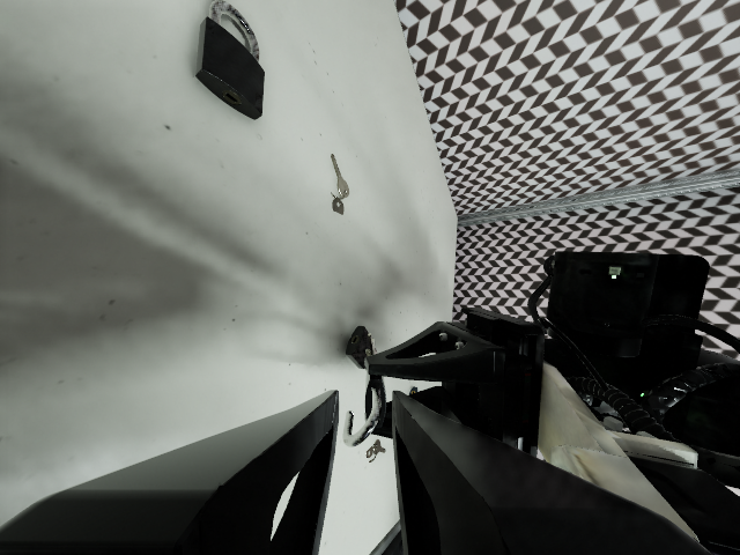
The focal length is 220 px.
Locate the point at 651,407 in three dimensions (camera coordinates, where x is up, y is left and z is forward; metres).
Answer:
(-0.079, -0.171, 0.134)

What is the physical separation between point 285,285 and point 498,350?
0.14m

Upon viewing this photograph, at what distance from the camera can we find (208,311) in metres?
0.11

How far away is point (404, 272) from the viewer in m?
0.34

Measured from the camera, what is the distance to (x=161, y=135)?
101mm

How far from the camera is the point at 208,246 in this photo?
0.379ft

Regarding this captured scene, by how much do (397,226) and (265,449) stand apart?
0.31 metres

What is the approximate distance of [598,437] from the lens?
8.5 cm

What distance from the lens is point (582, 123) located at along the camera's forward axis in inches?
18.68

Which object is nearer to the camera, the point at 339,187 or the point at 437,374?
the point at 437,374

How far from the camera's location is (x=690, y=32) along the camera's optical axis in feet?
1.12

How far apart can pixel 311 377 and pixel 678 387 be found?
0.23 metres

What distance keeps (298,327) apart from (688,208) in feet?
3.00

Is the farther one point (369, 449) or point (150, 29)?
point (369, 449)

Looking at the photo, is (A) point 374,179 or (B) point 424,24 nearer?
(A) point 374,179

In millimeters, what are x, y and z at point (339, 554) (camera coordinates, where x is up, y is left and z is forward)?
(-243, 27, 194)

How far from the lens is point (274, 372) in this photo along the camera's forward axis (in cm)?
14.6

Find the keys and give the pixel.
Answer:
(341,189)

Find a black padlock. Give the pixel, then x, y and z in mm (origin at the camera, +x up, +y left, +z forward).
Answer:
(378, 399), at (-66, -5, 119)
